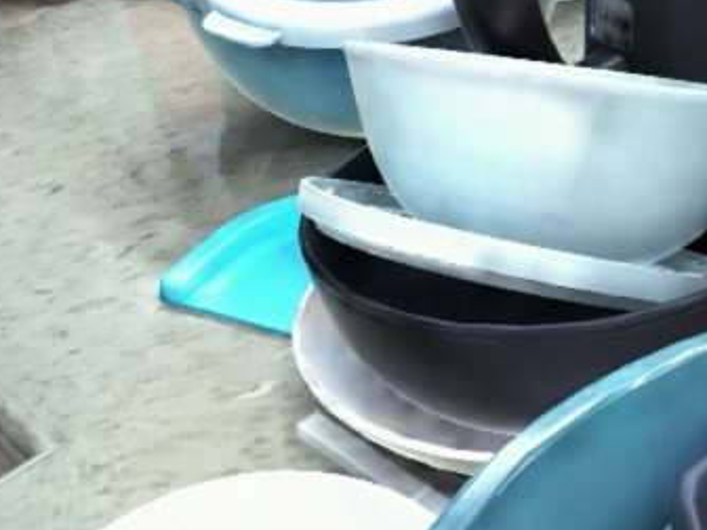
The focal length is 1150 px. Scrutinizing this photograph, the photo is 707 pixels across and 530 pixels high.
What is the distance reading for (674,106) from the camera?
328mm

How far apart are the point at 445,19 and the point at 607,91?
201 mm

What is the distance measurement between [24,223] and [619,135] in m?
0.390

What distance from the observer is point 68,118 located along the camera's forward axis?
2.448 ft

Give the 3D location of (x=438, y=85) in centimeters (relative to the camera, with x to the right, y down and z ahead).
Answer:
(2.5, -5.3, 34.3)

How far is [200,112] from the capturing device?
0.717 m

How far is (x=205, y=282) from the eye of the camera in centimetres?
53.3

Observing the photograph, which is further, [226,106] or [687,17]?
[226,106]

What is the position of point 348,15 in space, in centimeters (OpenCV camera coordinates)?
(-0.3, -11.0, 51.4)

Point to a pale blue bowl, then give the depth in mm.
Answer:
(546,173), 341 mm

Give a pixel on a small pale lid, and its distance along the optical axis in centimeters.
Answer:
[501, 268], 32.4 centimeters

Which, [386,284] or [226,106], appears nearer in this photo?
[386,284]

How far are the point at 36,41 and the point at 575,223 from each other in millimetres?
650

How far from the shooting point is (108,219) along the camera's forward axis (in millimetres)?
613

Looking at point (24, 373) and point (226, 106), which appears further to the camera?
point (226, 106)

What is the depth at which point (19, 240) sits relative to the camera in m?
0.609

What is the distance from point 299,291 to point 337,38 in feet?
0.372

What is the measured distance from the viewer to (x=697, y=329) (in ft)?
1.110

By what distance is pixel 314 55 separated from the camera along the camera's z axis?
55.7 centimetres
